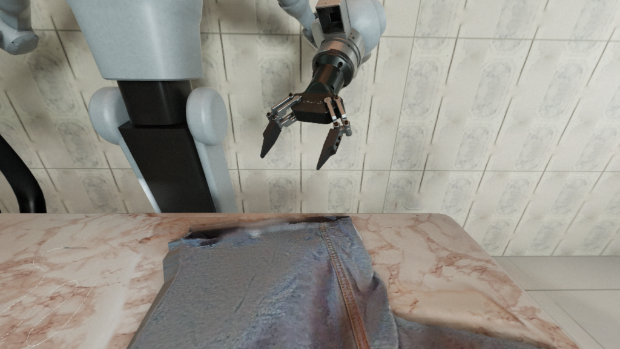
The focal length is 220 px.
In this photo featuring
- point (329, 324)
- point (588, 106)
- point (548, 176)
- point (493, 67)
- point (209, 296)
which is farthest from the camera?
point (548, 176)

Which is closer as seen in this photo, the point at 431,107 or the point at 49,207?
the point at 431,107

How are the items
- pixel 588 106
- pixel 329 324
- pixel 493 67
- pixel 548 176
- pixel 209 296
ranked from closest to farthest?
1. pixel 329 324
2. pixel 209 296
3. pixel 493 67
4. pixel 588 106
5. pixel 548 176

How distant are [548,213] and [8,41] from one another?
2.274 m

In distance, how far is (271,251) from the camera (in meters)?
0.310

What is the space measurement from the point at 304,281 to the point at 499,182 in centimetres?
130.9

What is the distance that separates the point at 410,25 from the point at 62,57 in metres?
1.349

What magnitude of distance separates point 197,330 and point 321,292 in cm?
12.9

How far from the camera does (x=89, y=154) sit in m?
1.038

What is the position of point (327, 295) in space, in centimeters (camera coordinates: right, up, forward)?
(2.0, -13.6, 25.2)

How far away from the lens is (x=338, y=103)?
0.311 m

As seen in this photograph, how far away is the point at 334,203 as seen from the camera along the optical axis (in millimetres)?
1174

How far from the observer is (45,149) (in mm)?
1026

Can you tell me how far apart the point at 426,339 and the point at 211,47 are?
1.043 meters

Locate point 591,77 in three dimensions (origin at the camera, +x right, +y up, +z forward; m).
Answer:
(1.177, 0.404, 0.938)

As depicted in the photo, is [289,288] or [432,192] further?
[432,192]

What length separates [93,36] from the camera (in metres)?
0.422

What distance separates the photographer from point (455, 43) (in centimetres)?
87.6

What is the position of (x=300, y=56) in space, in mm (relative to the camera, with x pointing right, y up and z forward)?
(-39, 465, 886)

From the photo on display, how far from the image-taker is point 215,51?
87.3 cm

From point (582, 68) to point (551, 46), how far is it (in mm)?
179

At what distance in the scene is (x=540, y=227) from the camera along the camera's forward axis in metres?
1.266

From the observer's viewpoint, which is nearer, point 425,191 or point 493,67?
point 493,67
